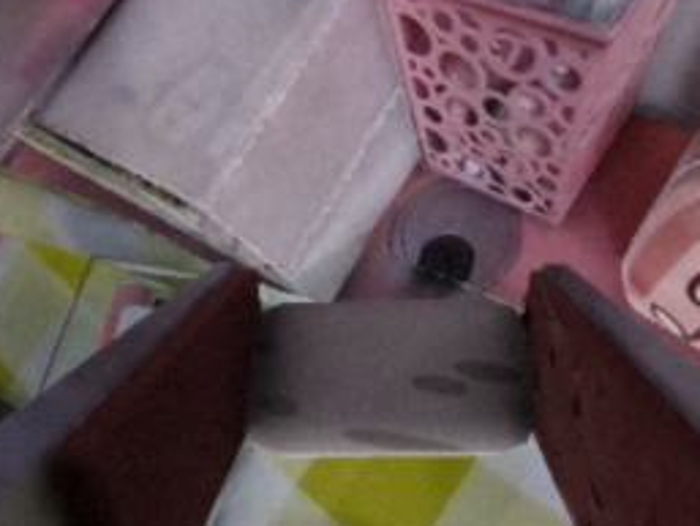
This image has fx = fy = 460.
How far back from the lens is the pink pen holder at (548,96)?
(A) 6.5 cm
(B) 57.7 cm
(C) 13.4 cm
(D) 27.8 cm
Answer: (C) 13.4 cm
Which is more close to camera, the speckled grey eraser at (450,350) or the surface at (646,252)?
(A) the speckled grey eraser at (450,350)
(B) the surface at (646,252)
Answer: (A) the speckled grey eraser at (450,350)
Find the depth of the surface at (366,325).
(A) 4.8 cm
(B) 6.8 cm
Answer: (B) 6.8 cm
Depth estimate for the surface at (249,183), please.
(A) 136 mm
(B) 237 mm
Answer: (A) 136 mm
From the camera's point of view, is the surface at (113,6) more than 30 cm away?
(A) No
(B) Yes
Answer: (A) No
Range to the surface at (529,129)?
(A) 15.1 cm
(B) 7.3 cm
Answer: (A) 15.1 cm
